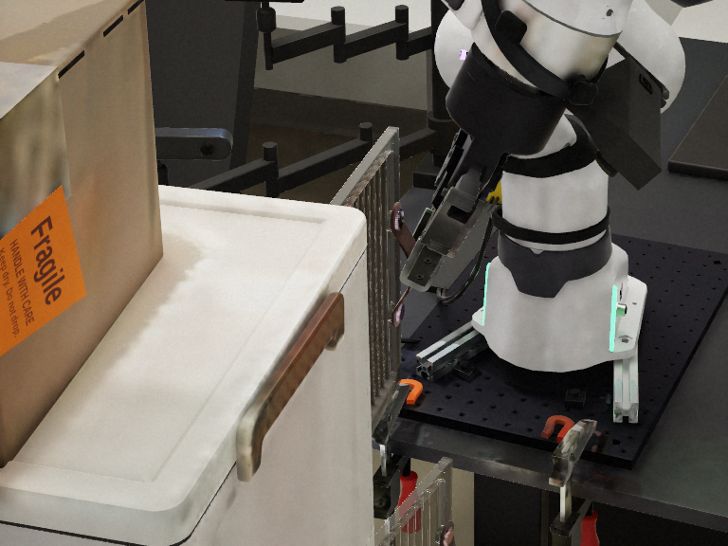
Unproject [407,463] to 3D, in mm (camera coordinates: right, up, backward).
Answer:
(47, -208, -1876)

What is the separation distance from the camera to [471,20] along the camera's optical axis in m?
1.103

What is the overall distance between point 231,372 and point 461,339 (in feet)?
3.531

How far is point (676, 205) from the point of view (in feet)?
7.373

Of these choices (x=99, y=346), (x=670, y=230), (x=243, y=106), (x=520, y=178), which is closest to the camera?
(x=99, y=346)

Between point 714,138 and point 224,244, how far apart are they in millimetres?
1534

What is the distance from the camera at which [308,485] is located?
3.088 ft

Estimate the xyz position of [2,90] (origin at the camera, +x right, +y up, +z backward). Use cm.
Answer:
(-16.1, 8.1, -76.1)

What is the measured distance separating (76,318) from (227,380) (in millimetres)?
81

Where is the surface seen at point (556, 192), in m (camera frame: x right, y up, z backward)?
(0.196, 0.081, -1.739)

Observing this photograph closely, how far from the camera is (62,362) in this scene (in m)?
0.827

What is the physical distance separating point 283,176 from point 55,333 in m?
1.318

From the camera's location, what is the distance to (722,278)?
80.77 inches

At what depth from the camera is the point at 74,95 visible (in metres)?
0.806

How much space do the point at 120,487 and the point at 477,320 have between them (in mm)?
1172

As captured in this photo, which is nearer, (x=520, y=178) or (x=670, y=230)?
(x=520, y=178)

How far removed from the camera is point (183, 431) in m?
0.801

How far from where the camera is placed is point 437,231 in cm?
113.0

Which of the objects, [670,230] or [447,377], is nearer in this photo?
[447,377]

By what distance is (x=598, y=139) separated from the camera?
109.0 cm

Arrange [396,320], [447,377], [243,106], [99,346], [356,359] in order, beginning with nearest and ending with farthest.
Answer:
[99,346] < [356,359] < [396,320] < [447,377] < [243,106]

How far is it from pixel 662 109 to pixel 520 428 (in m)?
0.367

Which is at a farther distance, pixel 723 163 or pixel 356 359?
pixel 723 163
